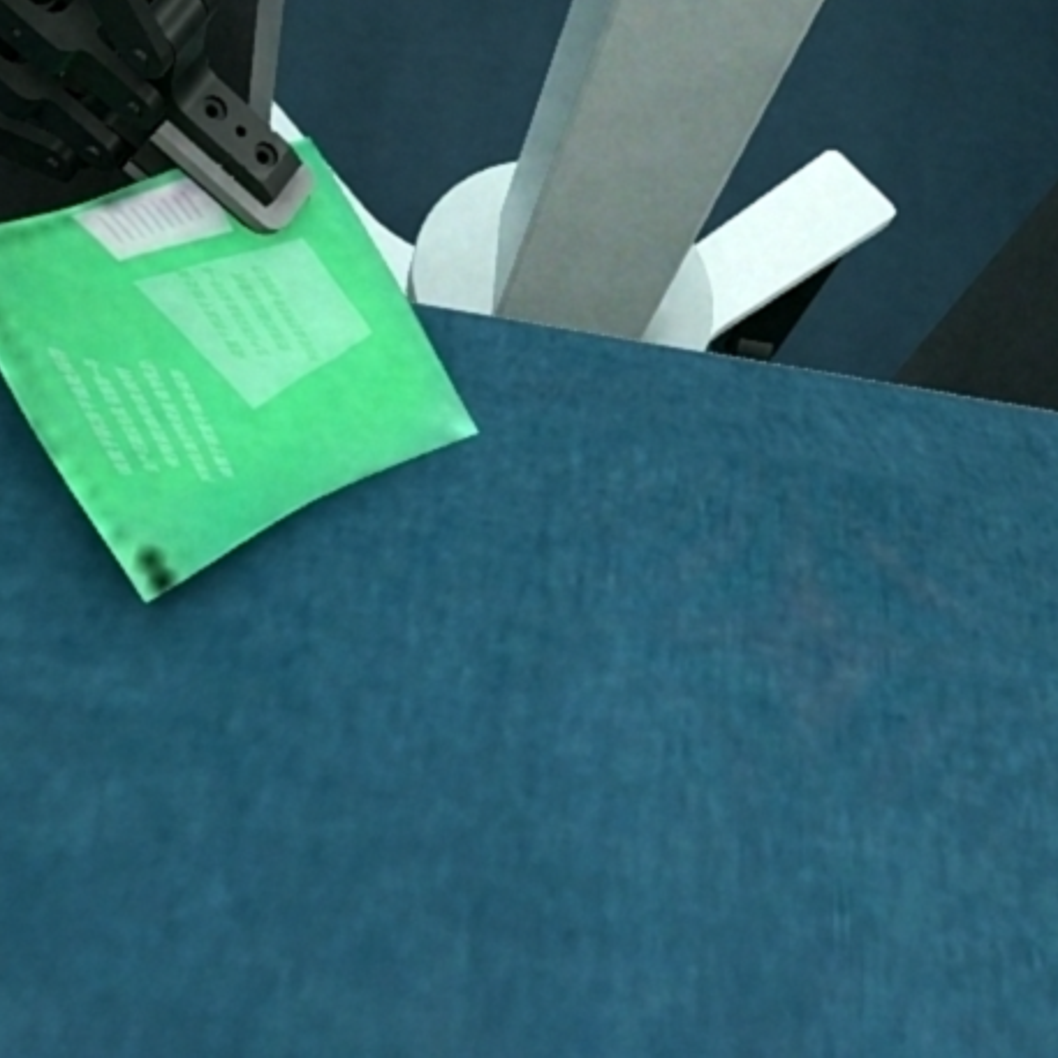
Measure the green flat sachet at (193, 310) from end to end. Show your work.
Real size ≈ 9.0 cm
Edges: (129, 187), (295, 508)
Apparent size = √((295 - 129)² + (508 - 187)²) = 361 px
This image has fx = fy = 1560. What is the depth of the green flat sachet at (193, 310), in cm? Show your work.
Depth = focal length · real size / apparent size = 1560 · 9.0 / 361 = 38.9 cm
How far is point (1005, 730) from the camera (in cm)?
37.6
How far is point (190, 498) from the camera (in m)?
0.352
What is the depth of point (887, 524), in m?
0.396
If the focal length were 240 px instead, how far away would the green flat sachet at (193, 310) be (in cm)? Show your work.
Depth = focal length · real size / apparent size = 240 · 9.0 / 361 = 6.0 cm
